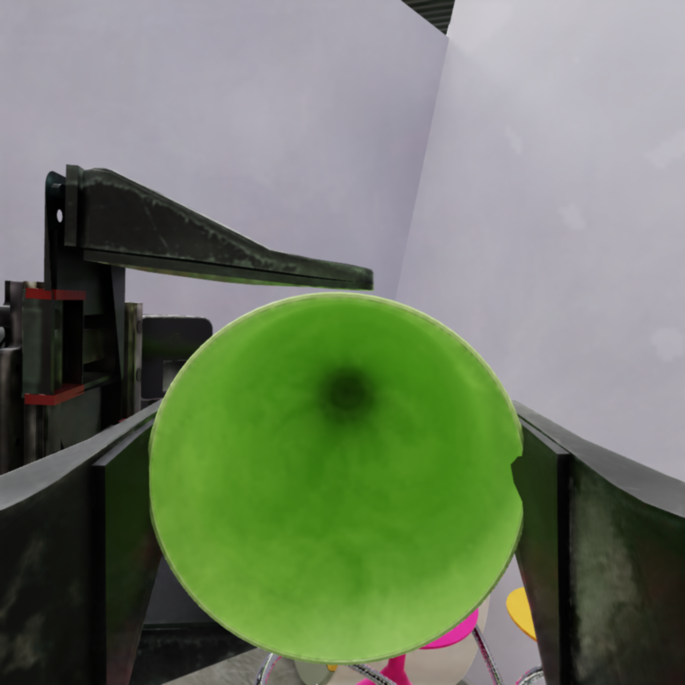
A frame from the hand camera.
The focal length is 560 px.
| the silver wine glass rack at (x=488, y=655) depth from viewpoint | 286 mm |
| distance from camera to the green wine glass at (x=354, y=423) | 224 mm |
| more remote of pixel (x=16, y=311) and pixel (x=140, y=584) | pixel (x=16, y=311) |
